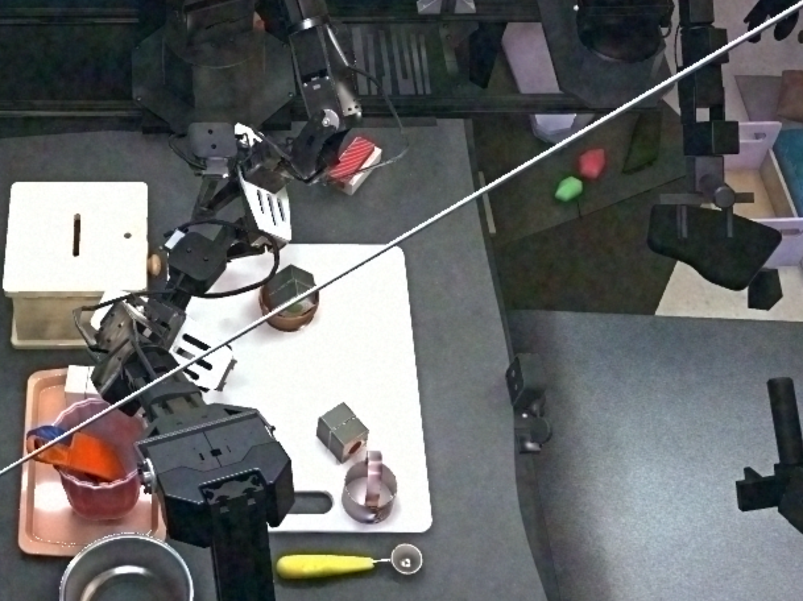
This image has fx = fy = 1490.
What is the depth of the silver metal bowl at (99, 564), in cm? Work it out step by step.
Real span ≈ 12.3 cm
Edge pixels: (61, 576), (190, 576)
Apparent span = 190 - 61 = 129 px
Distance from the camera = focal length * real span / apparent span = 1490 * 12.3 / 129 = 142.1 cm
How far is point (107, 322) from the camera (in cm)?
136.5
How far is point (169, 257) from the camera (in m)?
1.464
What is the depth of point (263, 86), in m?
1.867
